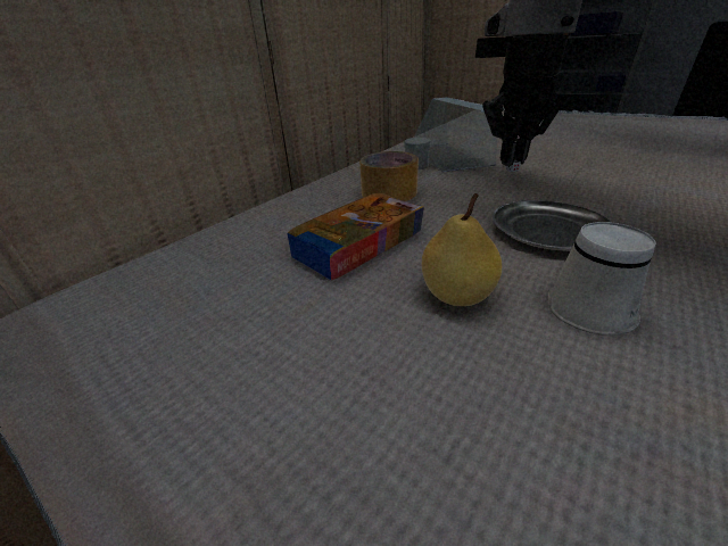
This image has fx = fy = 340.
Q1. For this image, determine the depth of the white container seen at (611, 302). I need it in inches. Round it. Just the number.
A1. 11

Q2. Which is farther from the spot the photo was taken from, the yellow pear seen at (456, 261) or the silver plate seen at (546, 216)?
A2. silver plate

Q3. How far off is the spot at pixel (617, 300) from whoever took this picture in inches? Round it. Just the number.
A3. 11

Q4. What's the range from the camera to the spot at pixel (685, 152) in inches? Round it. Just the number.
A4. 26

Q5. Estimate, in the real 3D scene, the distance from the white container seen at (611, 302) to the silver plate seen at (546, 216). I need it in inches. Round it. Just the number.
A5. 9

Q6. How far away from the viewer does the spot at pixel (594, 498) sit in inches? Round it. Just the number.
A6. 7

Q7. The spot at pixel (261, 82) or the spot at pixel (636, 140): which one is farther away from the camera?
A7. spot at pixel (636, 140)

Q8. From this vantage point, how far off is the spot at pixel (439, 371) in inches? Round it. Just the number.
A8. 10

